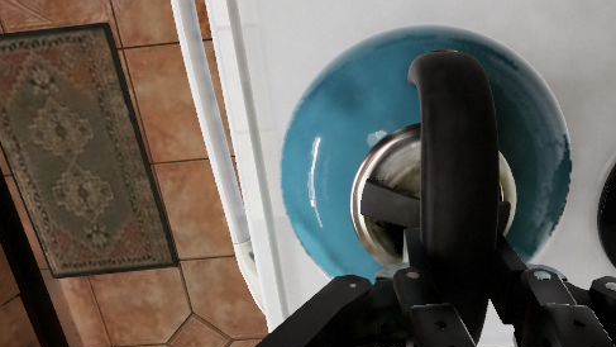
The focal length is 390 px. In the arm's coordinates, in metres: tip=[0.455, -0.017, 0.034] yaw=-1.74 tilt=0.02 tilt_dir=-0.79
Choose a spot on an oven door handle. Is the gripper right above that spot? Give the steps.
Oven door handle: at (194, 53)
Where the gripper would land: (435, 219)
Gap right in the image: about -0.208 m
Gap up in the image: about 0.091 m
Image right, in the arm's axes = (cos(yaw), sin(yaw)) = (cos(-1.74), sin(-1.74)) = (-0.168, -0.986)
Image up, in the arm's axes = (-sin(yaw), cos(yaw)) = (0.986, -0.168)
Move = gap right * image right + gap up * image up = -0.208 * (-0.168, -0.986) + 0.091 * (0.986, -0.168) = (0.125, 0.190) m
New position = tip + move = (0.455, -0.017) + (0.125, 0.190) = (0.580, 0.173) m
Distance to move = sqrt(0.125^2 + 0.190^2) = 0.227 m
Lined up (within 0.02 m)? 0.227 >= 0.02, so no
